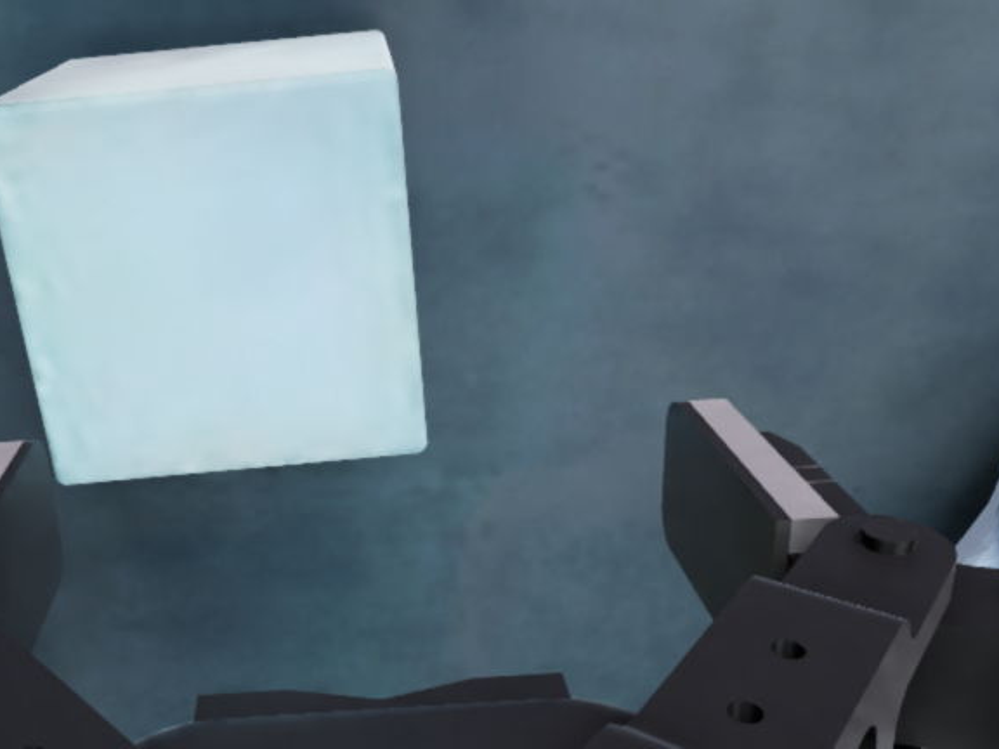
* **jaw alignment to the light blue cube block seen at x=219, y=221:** Left 2.3 cm; up 2.7 cm.
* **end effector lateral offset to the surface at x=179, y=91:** Left 2.8 cm.
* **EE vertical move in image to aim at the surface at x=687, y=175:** Up.
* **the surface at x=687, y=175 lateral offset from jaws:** Right 8.0 cm.
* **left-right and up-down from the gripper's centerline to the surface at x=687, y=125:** Right 7.9 cm; up 3.4 cm.
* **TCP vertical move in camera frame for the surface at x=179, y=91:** Up.
